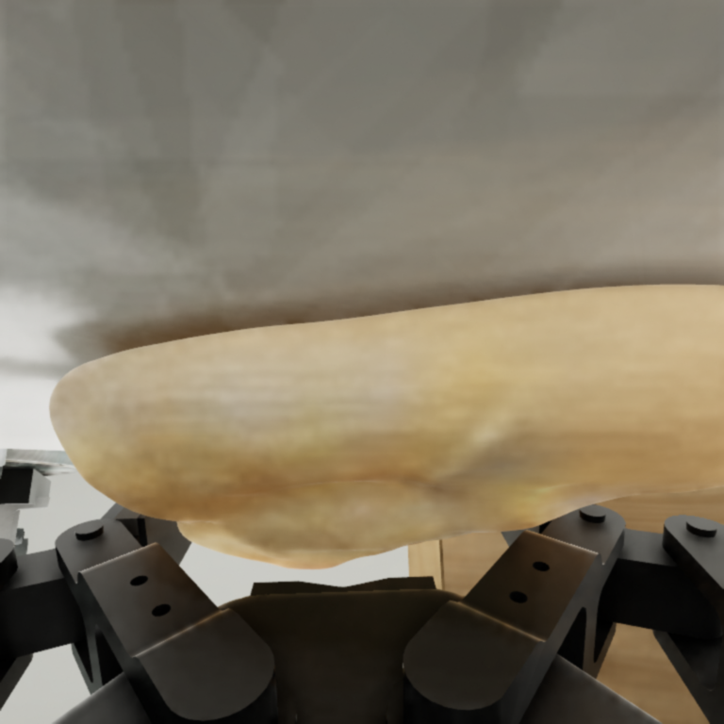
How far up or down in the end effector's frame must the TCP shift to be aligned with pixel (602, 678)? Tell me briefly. The gripper should go 8.4 cm down.
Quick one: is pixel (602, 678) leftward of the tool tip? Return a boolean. false
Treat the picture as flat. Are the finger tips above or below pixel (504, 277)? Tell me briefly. The finger tips appear below pixel (504, 277) in the picture.
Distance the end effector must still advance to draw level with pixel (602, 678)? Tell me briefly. Still 0.9 cm.
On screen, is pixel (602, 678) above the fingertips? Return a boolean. False.
